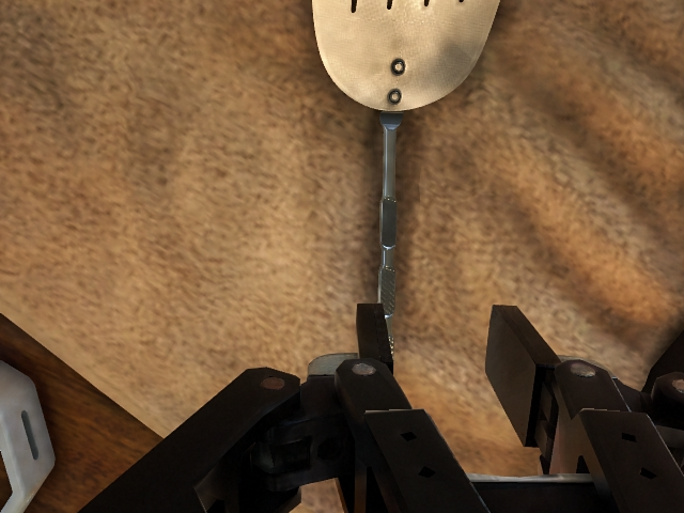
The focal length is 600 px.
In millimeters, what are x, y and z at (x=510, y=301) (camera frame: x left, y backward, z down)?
(-67, -239, 18)

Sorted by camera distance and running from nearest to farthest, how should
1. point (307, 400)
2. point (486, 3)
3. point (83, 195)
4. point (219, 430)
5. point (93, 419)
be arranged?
point (219, 430)
point (307, 400)
point (486, 3)
point (83, 195)
point (93, 419)

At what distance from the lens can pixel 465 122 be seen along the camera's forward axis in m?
0.235

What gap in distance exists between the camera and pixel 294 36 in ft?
0.742

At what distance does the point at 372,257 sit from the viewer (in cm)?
24.4

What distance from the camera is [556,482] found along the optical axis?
9.5 cm

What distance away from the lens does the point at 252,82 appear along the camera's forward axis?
231mm

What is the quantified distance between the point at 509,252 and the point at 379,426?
156 millimetres

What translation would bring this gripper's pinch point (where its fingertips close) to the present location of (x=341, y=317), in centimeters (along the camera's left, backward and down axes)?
(2.6, -6.9, 0.1)

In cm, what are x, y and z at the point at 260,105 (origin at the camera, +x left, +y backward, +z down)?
(3.1, -23.2, -5.8)

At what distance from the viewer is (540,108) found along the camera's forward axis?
9.06 inches

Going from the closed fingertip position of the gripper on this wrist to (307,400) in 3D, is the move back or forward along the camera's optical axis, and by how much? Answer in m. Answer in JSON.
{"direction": "back", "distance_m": 0.049}

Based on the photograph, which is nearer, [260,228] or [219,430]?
[219,430]

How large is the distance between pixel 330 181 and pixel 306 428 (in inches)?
5.23

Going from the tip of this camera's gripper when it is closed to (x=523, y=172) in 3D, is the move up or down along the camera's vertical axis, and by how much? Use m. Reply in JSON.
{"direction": "up", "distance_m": 0.056}

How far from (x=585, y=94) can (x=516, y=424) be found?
0.467 feet

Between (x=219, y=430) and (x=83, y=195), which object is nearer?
(x=219, y=430)

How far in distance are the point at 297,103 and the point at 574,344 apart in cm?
14.3

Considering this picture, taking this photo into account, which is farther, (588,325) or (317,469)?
(588,325)

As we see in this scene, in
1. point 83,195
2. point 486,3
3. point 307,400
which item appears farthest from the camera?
point 83,195

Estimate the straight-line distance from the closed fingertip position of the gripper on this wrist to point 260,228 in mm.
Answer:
98

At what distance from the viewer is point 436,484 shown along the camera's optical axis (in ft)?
0.275

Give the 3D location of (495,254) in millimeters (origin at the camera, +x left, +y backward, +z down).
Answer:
(-60, -238, -1)

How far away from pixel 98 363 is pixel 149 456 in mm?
169

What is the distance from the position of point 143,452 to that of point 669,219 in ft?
0.787

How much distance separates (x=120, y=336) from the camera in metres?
0.246

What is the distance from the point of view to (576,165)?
0.758 ft
